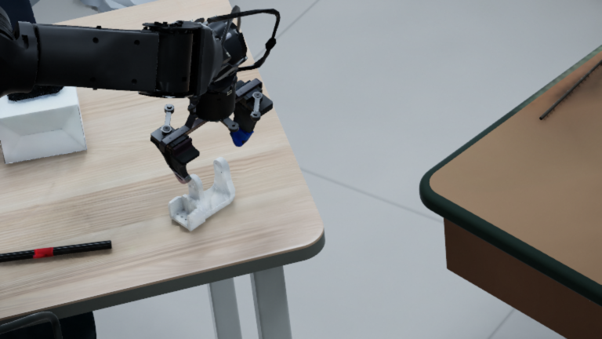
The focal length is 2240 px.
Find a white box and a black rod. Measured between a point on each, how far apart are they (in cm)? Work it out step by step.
White box: at (32, 118), depth ≈ 298.2 cm
Black rod: at (5, 258), depth ≈ 285.8 cm
Offset across the image ≈ 18.3 cm
Depth offset = 298.2 − 285.8 = 12.4 cm
Straight-line distance = √(offset across the image² + depth offset²) = √(18.3² + 12.4²) = 22.1 cm
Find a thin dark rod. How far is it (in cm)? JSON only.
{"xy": [541, 118], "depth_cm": 297.7}
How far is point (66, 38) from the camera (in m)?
2.435
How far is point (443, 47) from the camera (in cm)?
434.5
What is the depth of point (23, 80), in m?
2.417
